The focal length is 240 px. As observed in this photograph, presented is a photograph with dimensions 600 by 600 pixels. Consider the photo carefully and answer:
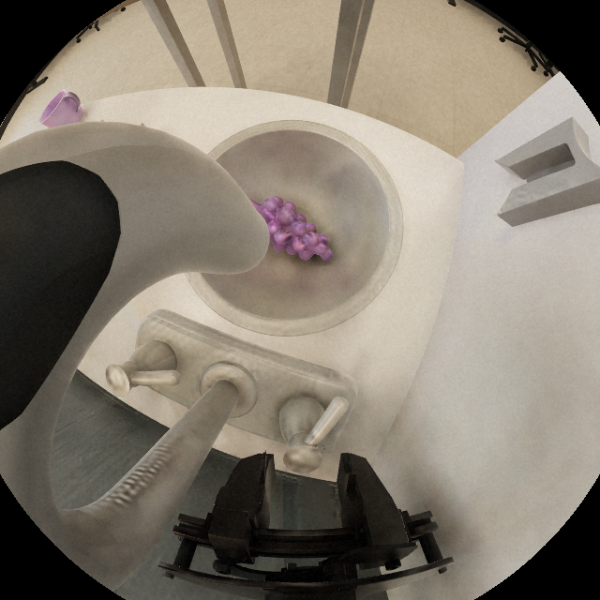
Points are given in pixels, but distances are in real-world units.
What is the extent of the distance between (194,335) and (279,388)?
6.3cm

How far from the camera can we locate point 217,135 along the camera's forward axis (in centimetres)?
14.9

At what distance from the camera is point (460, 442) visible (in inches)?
3.32

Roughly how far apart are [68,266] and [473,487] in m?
0.141

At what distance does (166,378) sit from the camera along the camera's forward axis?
3.91 inches

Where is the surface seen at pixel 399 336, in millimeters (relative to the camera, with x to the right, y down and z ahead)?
(69, 25, 153)

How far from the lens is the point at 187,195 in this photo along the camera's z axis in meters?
0.019

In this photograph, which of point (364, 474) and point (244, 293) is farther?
point (244, 293)

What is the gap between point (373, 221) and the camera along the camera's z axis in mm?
170

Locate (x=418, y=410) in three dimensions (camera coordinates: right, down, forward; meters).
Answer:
(0.078, 0.072, 0.132)

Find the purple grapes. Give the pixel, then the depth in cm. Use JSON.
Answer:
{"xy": [282, 221], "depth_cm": 17.2}

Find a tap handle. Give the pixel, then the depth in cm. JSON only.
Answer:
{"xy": [296, 430], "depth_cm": 10.8}

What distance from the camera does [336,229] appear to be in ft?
0.659

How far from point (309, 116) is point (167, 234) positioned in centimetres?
19.1

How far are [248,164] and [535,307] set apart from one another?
0.214 m

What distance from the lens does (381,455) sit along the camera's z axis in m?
0.149

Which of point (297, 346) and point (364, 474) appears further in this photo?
point (297, 346)

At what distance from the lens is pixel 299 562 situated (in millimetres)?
102

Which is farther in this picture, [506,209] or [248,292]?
[248,292]
